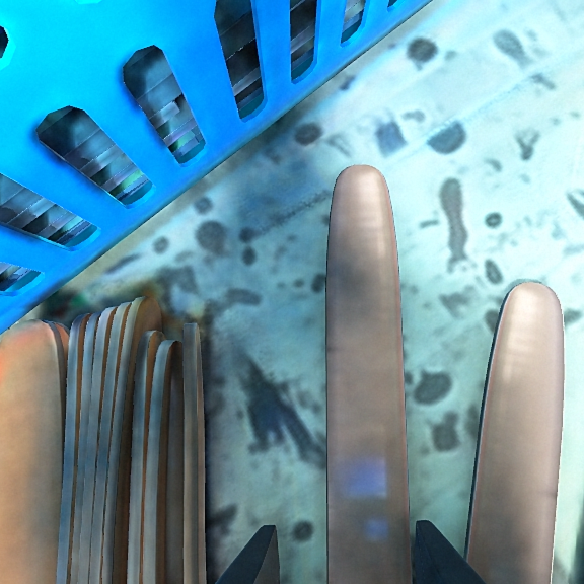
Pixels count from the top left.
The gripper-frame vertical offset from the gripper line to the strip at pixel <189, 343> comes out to 4cm up.
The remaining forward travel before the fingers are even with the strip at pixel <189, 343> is 3cm.
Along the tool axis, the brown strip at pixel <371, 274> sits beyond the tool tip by 5cm.
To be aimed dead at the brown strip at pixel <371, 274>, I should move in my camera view up.
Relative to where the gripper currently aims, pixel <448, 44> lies 3cm right and 12cm up.
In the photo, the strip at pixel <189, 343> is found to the left of the gripper.
